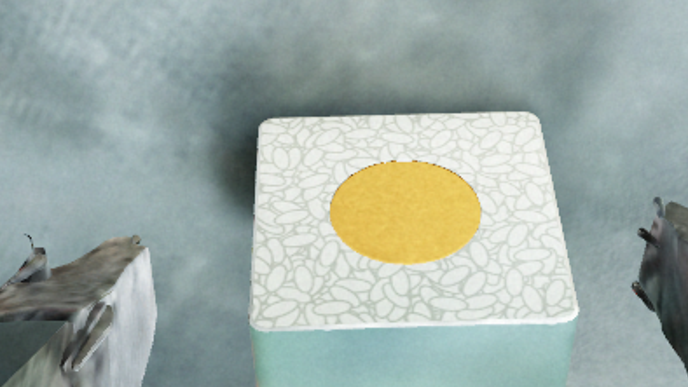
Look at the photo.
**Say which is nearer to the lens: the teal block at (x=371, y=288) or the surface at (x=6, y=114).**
the teal block at (x=371, y=288)

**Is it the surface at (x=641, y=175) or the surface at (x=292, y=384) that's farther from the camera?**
the surface at (x=641, y=175)

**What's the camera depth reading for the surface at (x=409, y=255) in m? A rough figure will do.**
0.14 m

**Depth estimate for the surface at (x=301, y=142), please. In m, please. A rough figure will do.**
0.16 m

